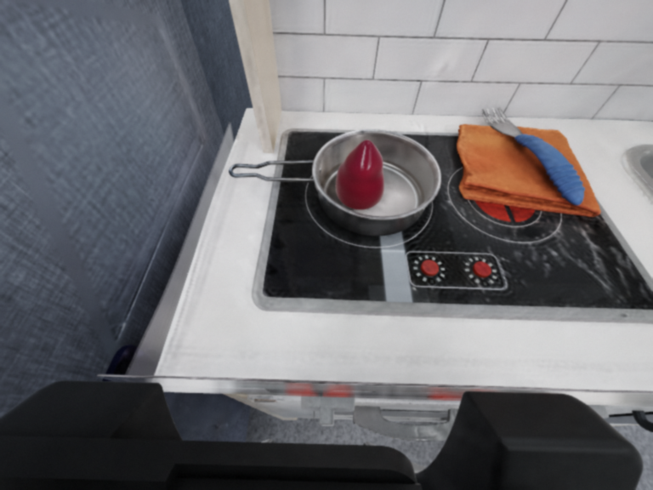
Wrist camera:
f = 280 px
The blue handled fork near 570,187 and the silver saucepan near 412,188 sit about 119 millimeters from each other.
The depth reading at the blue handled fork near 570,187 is 222 millimeters.
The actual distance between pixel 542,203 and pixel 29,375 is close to 380 millimeters.
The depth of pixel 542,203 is 232 millimeters.
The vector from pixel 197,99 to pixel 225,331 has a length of 337 millimeters.
